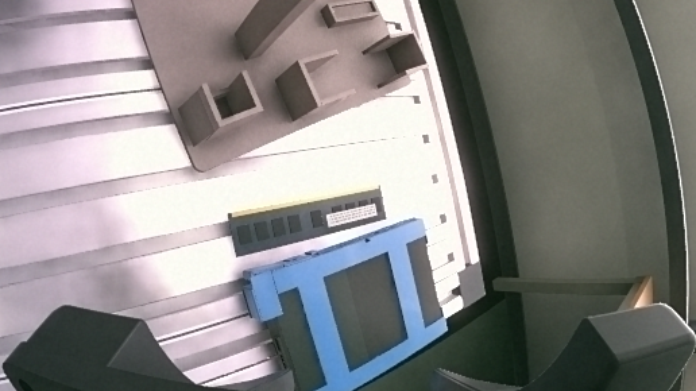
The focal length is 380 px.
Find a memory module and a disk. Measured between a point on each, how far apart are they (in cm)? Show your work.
Memory module: pixel (316, 216), depth ≈ 28.2 cm
Disk: pixel (341, 302), depth ≈ 26.2 cm
Gap across the image ≈ 6.3 cm
Depth gap = 28.2 - 26.2 = 2.0 cm
Total distance = √(gap across the image² + depth gap²) = √(6.3² + 2.0²) = 6.6 cm
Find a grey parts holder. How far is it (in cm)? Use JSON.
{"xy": [296, 55], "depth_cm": 28.9}
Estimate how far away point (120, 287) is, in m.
0.196
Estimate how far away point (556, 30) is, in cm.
131.6
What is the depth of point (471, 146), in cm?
170.0
